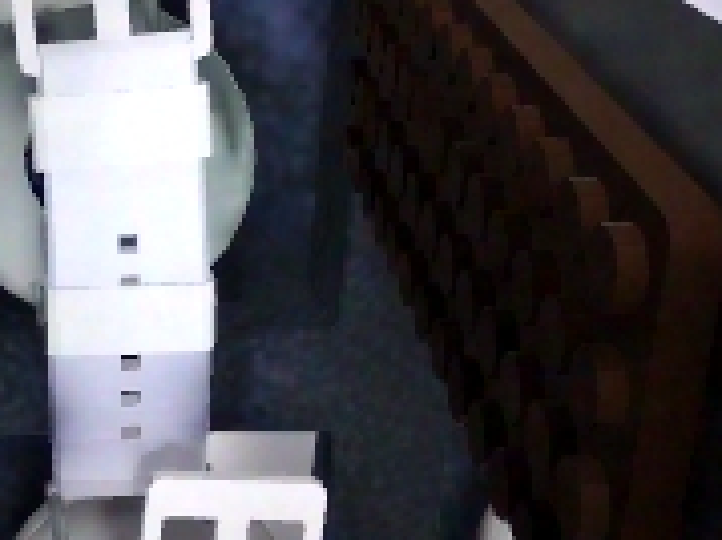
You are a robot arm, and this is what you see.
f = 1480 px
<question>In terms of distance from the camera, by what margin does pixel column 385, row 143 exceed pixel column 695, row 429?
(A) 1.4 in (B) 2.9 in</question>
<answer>A</answer>
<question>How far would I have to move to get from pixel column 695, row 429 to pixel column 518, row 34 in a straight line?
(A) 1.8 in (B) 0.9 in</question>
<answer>B</answer>
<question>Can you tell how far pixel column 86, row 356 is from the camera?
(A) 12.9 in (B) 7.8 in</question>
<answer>B</answer>
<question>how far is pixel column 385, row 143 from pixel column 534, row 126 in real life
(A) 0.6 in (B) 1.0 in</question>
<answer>B</answer>
